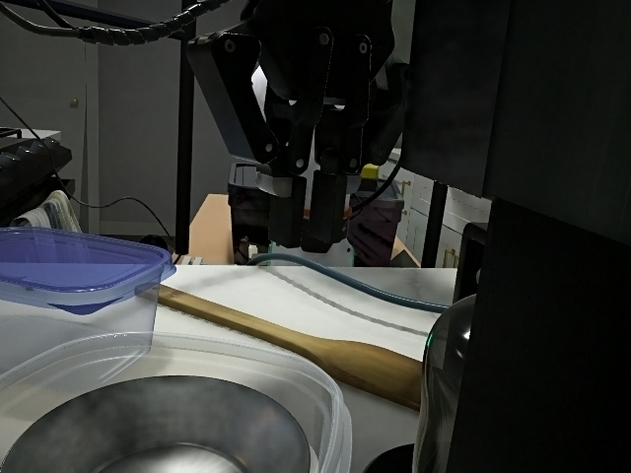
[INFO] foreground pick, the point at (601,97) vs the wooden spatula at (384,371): The point at (601,97).
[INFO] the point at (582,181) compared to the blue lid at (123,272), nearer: The point at (582,181).
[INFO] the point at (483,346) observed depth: 0.125 meters.
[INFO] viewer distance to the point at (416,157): 0.167 meters.
